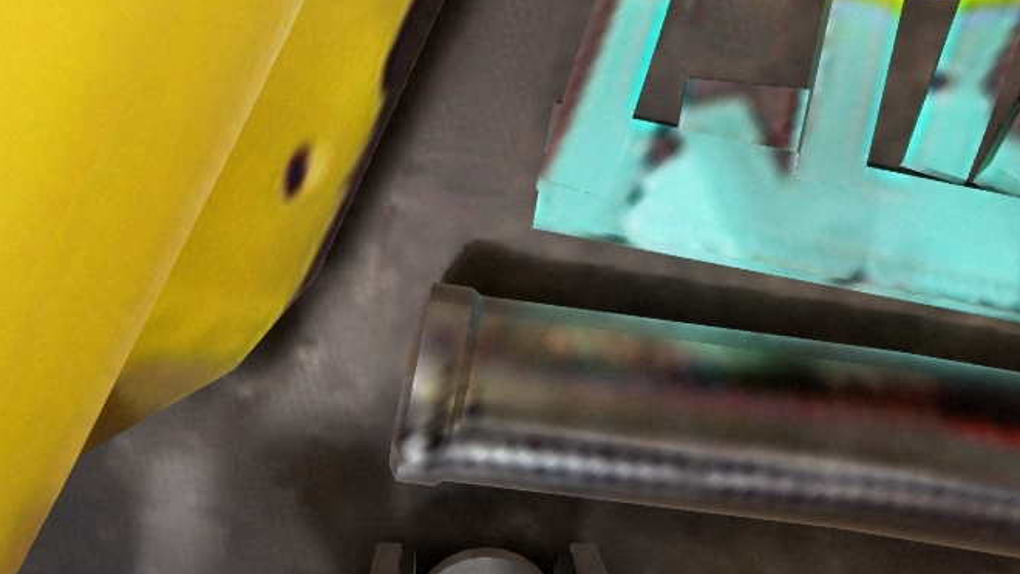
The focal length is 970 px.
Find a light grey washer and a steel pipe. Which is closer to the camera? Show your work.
Light grey washer: pixel (472, 571), depth: about 16.9 cm
Steel pipe: pixel (493, 407), depth: about 13.6 cm
Compare the depths: 13.6 < 16.9
Closer to the camera: steel pipe
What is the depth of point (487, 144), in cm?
16.1
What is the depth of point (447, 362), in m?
0.13
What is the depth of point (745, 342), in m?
0.14
